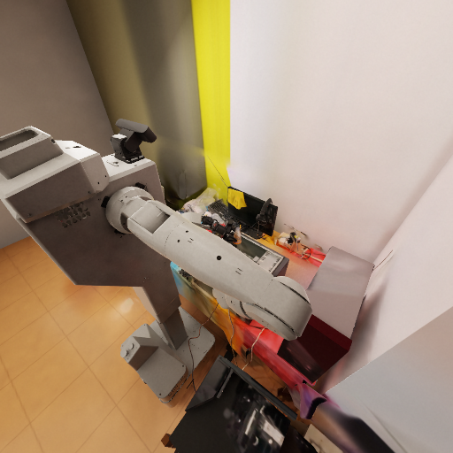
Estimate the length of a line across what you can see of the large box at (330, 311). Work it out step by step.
True span ≈ 60.3 cm
Edges: (301, 375), (357, 256)
Span in the image = sqrt((357 - 301)^2 + (375 - 256)^2) = 132 px
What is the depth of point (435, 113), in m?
0.861
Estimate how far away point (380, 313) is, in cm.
76.1
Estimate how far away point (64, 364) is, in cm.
162.5
